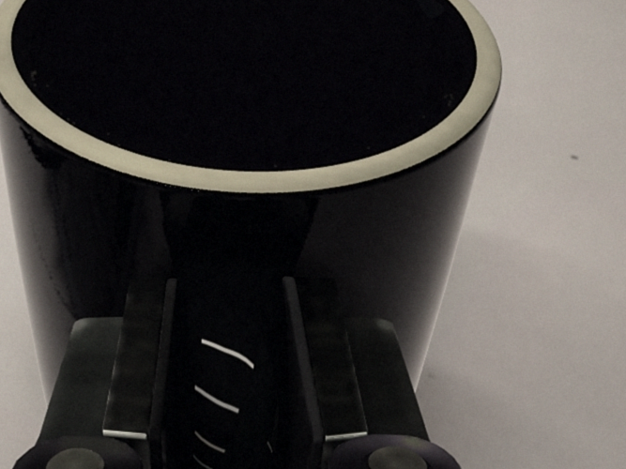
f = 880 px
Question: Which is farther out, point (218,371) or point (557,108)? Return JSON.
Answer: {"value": "point (557,108)"}

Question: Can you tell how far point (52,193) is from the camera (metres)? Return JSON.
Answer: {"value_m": 0.12}

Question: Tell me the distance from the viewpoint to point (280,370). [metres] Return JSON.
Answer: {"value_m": 0.11}

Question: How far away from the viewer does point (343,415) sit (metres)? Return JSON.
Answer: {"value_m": 0.09}

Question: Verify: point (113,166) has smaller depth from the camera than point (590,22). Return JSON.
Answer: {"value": true}

